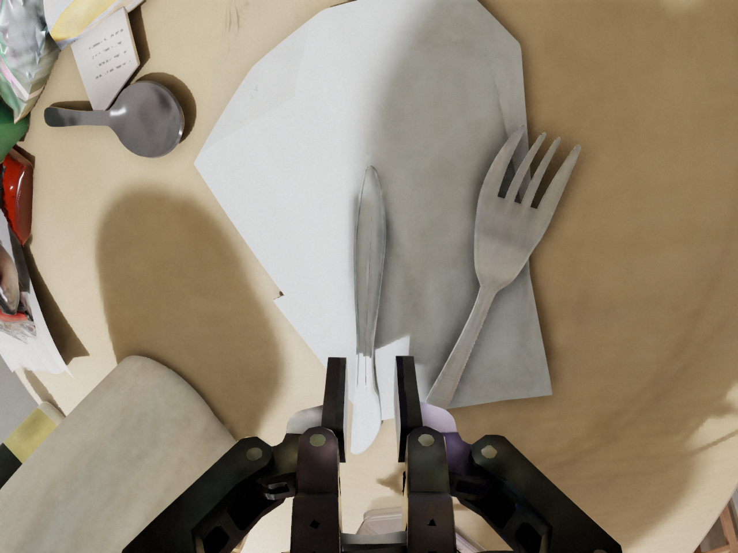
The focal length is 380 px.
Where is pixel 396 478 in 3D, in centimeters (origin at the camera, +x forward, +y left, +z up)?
(21.9, -1.8, -12.8)

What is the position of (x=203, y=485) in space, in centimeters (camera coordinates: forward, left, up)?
(9.0, 4.7, -5.9)

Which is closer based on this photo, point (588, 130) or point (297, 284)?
point (588, 130)

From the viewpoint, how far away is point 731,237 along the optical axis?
0.100m

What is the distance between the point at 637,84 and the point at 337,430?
14.9cm

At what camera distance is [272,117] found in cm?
13.0

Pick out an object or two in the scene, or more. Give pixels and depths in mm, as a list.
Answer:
- utensil (520, 233): 123 mm
- small white rectangle (104, 70): 130 mm
- dark grey spoon (144, 122): 145 mm

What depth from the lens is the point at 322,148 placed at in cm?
13.1

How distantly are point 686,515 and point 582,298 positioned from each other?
0.774ft

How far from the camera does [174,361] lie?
0.226 meters

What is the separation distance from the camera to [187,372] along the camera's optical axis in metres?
0.228

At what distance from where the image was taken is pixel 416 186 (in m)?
0.128

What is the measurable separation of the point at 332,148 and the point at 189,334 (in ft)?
0.471

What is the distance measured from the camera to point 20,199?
0.189m

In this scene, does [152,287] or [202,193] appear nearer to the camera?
[202,193]

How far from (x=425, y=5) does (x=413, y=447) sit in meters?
0.134

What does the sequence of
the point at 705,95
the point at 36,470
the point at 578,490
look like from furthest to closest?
the point at 578,490 → the point at 36,470 → the point at 705,95

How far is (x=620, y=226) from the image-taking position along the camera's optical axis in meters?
0.115
